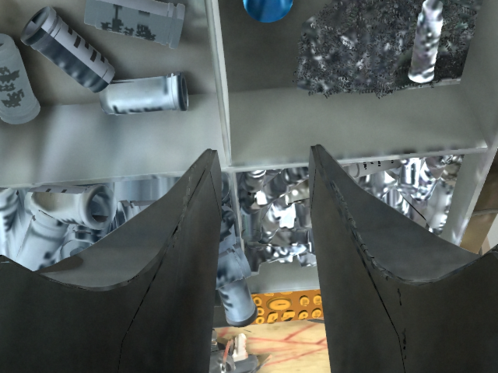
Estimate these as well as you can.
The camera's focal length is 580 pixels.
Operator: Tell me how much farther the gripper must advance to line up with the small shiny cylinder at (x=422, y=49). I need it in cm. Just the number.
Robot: 5.4
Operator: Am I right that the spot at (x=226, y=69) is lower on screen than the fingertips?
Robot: no
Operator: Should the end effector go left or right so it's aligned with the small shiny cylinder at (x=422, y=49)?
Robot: right
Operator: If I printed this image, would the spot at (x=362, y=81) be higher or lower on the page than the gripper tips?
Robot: higher
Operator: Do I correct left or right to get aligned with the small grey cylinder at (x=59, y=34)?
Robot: left
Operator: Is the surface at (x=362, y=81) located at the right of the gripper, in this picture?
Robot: yes
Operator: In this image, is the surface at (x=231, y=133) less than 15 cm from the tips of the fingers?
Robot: yes
